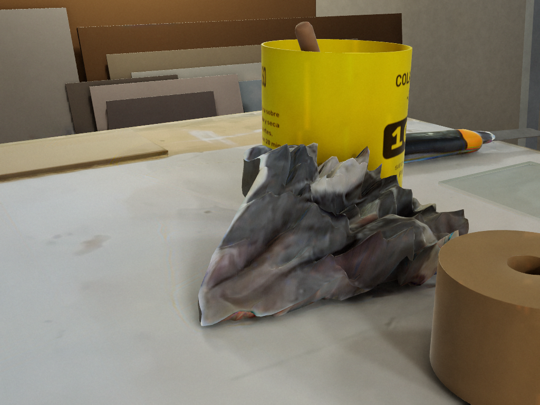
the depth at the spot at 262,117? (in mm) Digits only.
411
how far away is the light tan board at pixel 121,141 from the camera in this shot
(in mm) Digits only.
617
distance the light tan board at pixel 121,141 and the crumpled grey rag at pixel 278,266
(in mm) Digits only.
362
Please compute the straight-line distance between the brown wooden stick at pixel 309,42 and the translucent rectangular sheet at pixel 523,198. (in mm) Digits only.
202
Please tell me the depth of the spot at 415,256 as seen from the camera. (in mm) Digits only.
300
